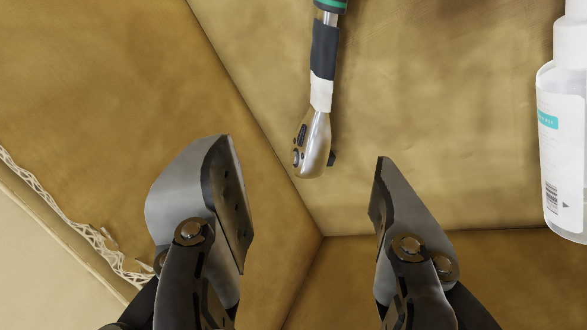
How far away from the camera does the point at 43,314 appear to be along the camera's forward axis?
5.57 inches

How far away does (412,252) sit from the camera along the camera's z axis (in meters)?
0.08

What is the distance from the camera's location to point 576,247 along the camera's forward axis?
180 millimetres

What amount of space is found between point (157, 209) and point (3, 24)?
4.85 inches

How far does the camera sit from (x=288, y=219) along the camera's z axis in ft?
0.86

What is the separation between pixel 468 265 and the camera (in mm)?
203

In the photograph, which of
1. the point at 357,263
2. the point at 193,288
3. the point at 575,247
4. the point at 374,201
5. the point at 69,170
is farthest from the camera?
the point at 357,263

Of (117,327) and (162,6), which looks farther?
(162,6)

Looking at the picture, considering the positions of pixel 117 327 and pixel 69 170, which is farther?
pixel 69 170

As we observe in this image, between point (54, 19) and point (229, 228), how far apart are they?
0.14 metres

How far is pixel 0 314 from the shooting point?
0.440 ft

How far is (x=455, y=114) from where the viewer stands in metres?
0.18

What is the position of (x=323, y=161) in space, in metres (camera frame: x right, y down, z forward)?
(0.022, -0.003, 0.215)

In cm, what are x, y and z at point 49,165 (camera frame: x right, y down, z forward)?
(-10.8, 0.0, 13.3)

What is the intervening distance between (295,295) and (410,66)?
195mm

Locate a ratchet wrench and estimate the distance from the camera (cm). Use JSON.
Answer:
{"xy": [325, 48], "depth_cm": 16.8}

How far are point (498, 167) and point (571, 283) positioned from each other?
0.235ft

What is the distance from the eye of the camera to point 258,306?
21.7 centimetres
